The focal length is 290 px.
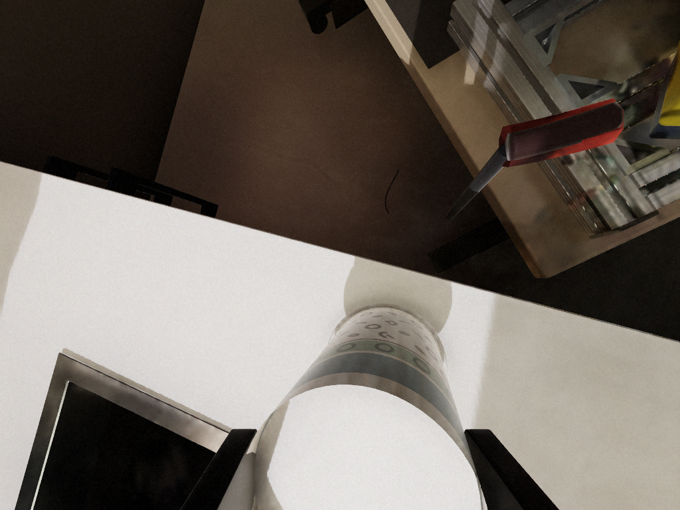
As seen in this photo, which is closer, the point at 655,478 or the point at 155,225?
the point at 655,478

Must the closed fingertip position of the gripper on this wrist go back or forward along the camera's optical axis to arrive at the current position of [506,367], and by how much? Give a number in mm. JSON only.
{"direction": "forward", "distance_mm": 97}

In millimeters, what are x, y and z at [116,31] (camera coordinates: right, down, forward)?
(-1047, -1047, 1379)

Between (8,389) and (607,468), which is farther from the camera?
(8,389)

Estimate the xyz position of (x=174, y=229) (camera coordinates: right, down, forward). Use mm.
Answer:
(-135, -21, 240)

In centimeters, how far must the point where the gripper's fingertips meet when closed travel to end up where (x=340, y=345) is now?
3.3

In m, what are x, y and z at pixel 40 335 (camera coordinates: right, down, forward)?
(-0.266, 0.072, 0.262)

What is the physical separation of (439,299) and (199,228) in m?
0.19

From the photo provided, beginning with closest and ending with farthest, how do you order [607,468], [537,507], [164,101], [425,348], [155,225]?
[537,507], [425,348], [607,468], [155,225], [164,101]

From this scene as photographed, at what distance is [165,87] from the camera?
1302 millimetres

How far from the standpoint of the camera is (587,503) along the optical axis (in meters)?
0.17

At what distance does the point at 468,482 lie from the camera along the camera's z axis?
6.7 centimetres

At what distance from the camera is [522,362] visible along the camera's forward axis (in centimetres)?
18.3

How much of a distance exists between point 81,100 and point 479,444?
198.7cm

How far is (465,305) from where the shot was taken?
0.19 metres

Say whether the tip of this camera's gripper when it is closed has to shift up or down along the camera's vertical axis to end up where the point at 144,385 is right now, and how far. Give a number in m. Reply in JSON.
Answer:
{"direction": "down", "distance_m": 0.047}

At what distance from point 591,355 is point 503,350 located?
4.8cm

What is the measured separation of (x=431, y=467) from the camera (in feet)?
0.23

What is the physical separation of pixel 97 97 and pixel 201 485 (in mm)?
1892

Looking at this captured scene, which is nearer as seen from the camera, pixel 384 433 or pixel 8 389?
pixel 384 433

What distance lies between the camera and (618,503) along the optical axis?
0.17 metres

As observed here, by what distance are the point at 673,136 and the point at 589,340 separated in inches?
7.36

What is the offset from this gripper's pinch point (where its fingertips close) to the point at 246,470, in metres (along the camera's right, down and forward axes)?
(-0.029, -0.006, -0.015)

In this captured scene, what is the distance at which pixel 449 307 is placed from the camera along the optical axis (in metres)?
0.19

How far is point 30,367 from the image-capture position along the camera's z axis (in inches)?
10.30

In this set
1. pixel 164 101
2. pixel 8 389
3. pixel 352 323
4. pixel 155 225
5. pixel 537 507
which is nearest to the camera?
pixel 537 507

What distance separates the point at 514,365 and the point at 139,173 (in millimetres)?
1556
